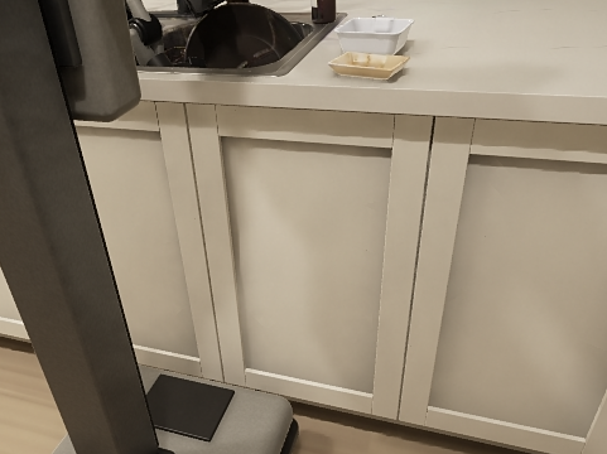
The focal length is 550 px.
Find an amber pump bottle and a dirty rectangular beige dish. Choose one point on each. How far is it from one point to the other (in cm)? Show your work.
Amber pump bottle: pixel (323, 15), depth: about 124.2 cm
Dirty rectangular beige dish: pixel (369, 63), depth: about 93.9 cm
Offset across the image: about 22.5 cm
Depth offset = 124.2 - 93.9 = 30.3 cm
Straight-line distance = sqrt(offset across the image^2 + depth offset^2) = sqrt(22.5^2 + 30.3^2) = 37.7 cm
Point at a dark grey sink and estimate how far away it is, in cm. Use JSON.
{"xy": [303, 25], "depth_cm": 129.5}
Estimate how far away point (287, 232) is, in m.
1.11
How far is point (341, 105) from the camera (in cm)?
88.8
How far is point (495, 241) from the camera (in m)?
0.97
